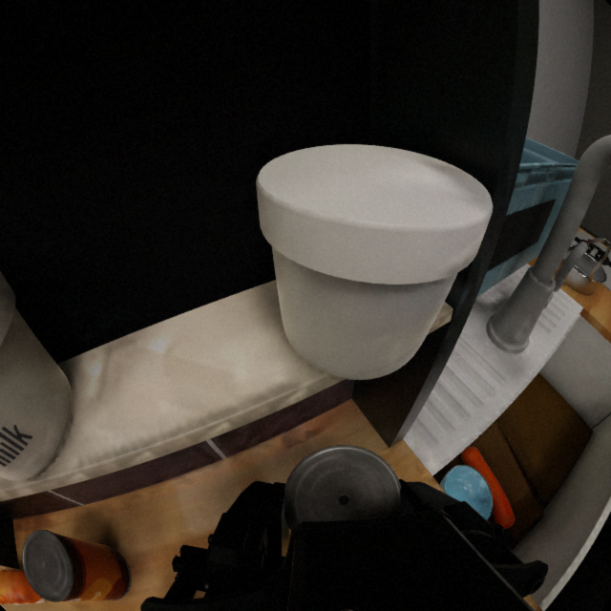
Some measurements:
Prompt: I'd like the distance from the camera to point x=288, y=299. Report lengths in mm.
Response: 67 millimeters

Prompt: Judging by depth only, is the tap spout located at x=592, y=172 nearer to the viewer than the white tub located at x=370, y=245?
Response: no

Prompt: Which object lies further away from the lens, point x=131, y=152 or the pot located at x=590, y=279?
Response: the pot located at x=590, y=279

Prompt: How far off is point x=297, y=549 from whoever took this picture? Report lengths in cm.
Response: 3.5 centimeters

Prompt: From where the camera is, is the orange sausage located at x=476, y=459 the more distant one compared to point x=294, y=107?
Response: yes

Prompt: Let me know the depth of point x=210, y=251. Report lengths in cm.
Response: 9.6 centimeters

